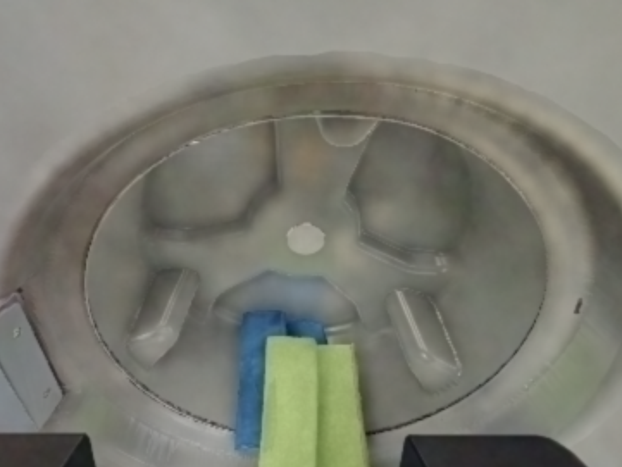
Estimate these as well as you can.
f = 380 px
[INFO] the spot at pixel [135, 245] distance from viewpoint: 241 millimeters
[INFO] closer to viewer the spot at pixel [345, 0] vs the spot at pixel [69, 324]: the spot at pixel [345, 0]
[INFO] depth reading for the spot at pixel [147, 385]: 232 millimeters
